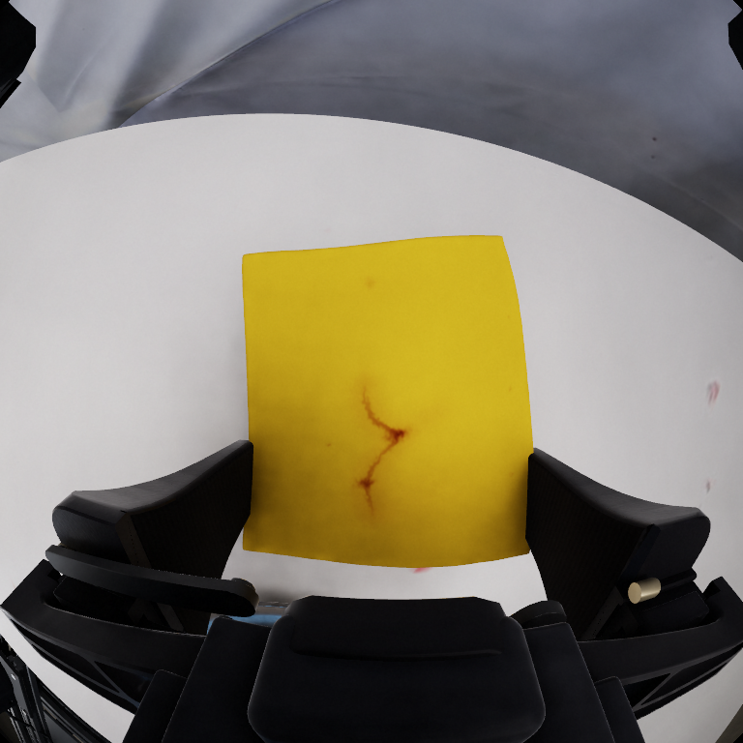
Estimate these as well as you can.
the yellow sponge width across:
3.8 in
